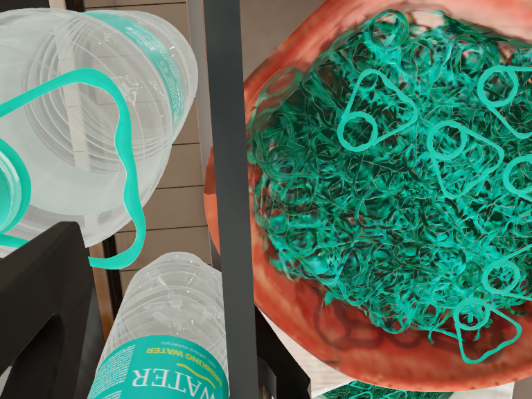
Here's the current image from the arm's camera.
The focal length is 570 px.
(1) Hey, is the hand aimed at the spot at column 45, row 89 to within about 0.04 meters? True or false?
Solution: false
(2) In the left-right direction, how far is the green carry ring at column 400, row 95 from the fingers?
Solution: 0.100 meters right
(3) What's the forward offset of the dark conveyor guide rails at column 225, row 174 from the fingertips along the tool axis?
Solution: 0.195 meters
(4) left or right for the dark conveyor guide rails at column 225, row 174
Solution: left
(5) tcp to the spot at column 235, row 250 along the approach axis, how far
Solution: 0.178 meters
